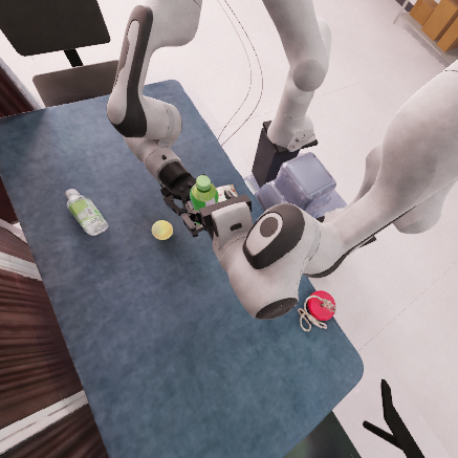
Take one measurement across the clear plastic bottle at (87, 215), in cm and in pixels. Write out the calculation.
Physical size ≈ 14.9 cm
Edges: (71, 193), (100, 232)
Size in pixels = √((100 − 71)² + (232 − 193)²) = 49 px
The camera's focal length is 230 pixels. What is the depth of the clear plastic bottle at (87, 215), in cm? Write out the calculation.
Depth = focal length × physical size / size in pixels = 230 × 14.9 / 49 = 69.9 cm
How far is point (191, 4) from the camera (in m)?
0.498
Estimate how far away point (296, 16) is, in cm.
60.1
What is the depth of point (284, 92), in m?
0.823
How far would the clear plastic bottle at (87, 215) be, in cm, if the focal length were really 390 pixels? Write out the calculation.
Depth = focal length × physical size / size in pixels = 390 × 14.9 / 49 = 118.6 cm
